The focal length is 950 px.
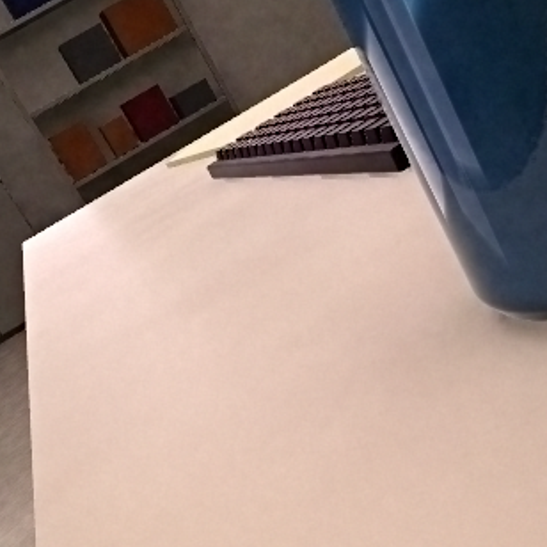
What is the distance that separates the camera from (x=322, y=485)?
0.210 metres

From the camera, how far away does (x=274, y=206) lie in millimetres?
548

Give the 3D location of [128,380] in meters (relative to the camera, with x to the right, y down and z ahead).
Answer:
(-0.057, 0.043, 0.374)

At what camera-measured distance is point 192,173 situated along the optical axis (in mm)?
919

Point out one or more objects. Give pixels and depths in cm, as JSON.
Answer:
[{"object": "desk mug", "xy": [531, 100], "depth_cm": 19.9}]

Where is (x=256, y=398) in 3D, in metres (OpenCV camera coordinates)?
(-0.005, 0.038, 0.282)

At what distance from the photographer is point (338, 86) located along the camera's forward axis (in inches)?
29.44

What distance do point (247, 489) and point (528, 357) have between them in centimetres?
7.4

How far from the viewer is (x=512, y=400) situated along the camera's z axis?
0.658ft

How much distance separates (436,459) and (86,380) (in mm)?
243

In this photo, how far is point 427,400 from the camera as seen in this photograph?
222 mm

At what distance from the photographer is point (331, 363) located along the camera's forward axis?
0.277 metres

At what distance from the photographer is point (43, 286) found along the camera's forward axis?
744 millimetres
